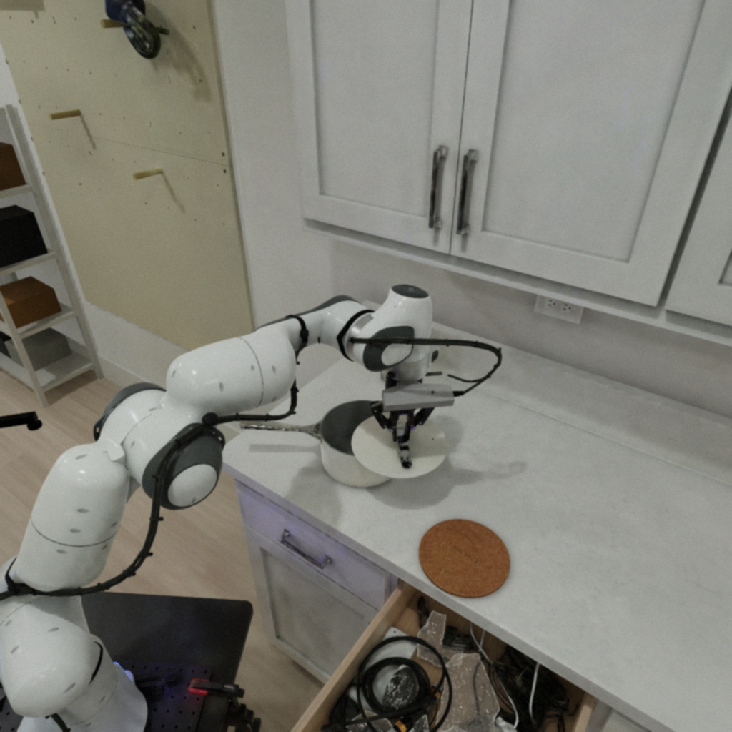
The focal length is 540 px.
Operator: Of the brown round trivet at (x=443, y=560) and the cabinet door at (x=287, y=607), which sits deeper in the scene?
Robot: the cabinet door
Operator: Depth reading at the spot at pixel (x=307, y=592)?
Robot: approx. 1465 mm
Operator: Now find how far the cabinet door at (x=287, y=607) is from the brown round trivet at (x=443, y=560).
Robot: approx. 722 mm
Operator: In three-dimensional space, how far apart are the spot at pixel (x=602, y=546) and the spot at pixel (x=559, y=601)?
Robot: approx. 178 mm
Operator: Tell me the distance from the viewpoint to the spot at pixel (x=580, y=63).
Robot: approx. 796 mm
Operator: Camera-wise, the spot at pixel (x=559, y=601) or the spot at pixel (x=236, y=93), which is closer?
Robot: the spot at pixel (x=559, y=601)
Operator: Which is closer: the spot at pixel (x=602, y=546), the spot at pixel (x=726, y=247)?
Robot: the spot at pixel (x=726, y=247)
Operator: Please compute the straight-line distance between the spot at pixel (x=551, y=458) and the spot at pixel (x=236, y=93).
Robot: approx. 1395 mm
